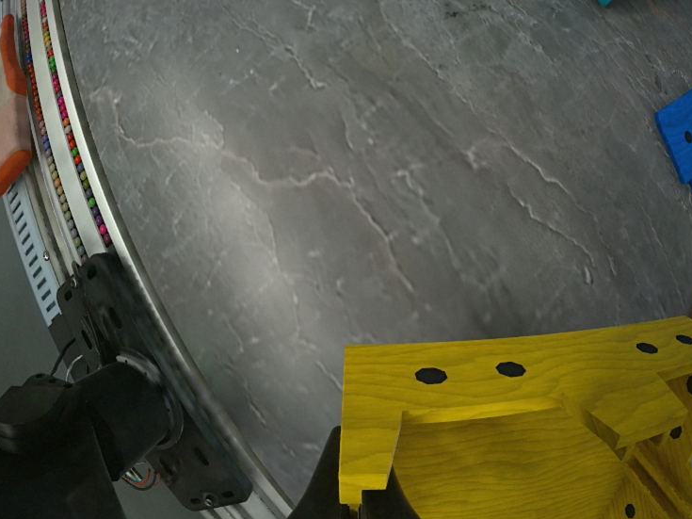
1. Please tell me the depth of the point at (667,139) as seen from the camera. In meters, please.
Roughly 0.152 m from the viewpoint.
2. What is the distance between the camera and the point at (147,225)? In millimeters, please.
It's roughly 206 mm from the lens.
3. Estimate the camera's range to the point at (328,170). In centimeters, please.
It's 18.8 cm away.
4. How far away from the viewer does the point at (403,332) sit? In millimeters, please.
The depth is 192 mm.
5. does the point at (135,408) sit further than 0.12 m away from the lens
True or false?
True
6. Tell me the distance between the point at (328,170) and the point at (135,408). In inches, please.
About 6.8 in apart.
